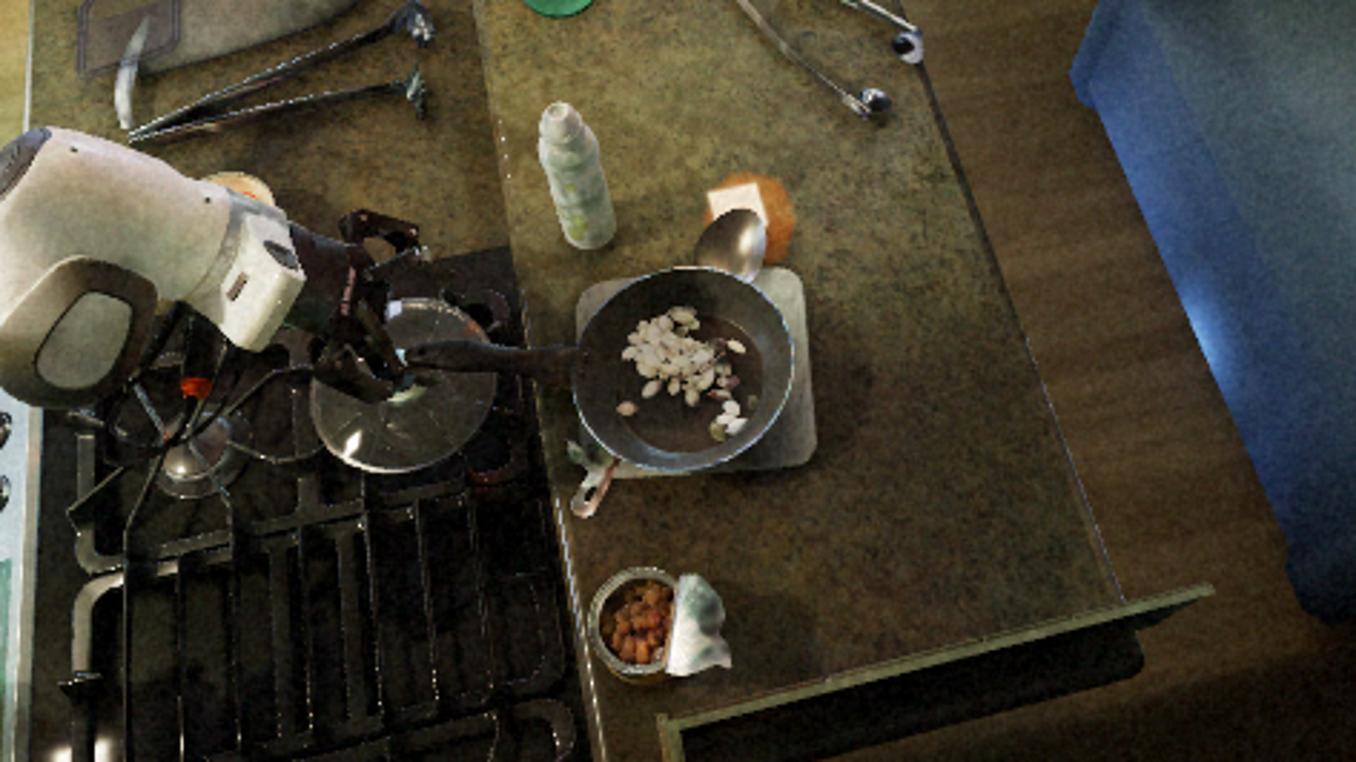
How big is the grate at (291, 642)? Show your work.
Actual span: about 45.8 cm
Endpoints: (66, 695), (552, 582)
Apparent span = sqrt((552 - 66)^2 + (695 - 582)^2) = 499 px
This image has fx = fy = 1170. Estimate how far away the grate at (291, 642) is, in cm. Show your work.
Distance from the camera = focal length * actual span / apparent span = 1170 * 45.8 / 499 = 107.4 cm
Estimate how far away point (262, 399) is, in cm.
126.1
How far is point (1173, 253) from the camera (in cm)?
225.1
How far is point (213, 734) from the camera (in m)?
1.11
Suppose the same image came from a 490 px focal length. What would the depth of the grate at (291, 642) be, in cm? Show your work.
Distance from the camera = focal length * actual span / apparent span = 490 * 45.8 / 499 = 45.0 cm
